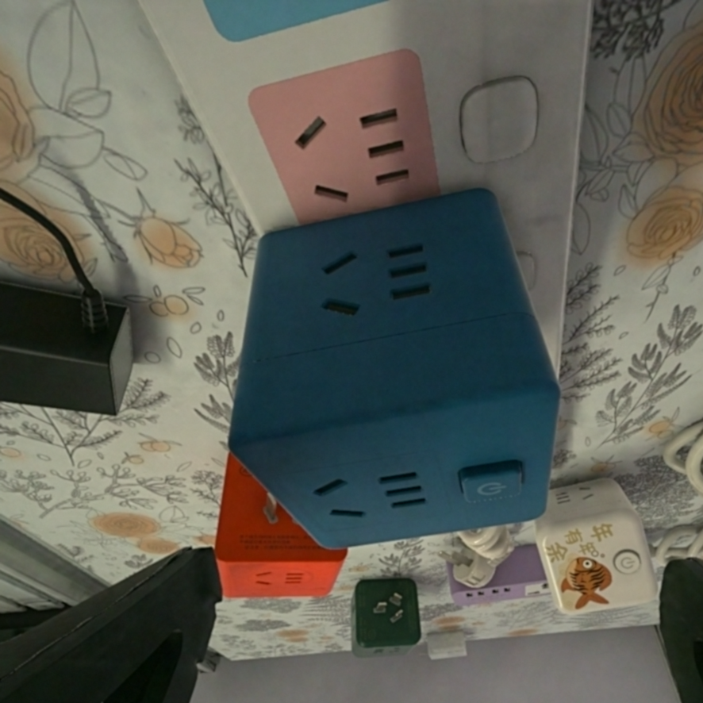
Q: Is the white cube plug adapter at pixel <588, 532> inside 400 mm of the manipulator's finger tips? Return a boolean.
A: true
Q: Please say whether the black power adapter at pixel <62, 359> lies to the right of the robot's hand. Return a boolean.
A: false
Q: Work out how much the end effector should move sideways and vertically to point at the dark green plug adapter at pixel <393, 610>. Answer in mm.
A: 24 mm to the left, 278 mm down
Q: Which way and how far, horizontally and vertically, to line the fingers up with the surface at <362, 59>? Answer in mm.
A: 14 mm to the left, 88 mm up
Q: how to center the jaws on the surface at <307, 410>? left or right, up or down, how much
Answer in mm.
A: 22 mm to the left, 32 mm up
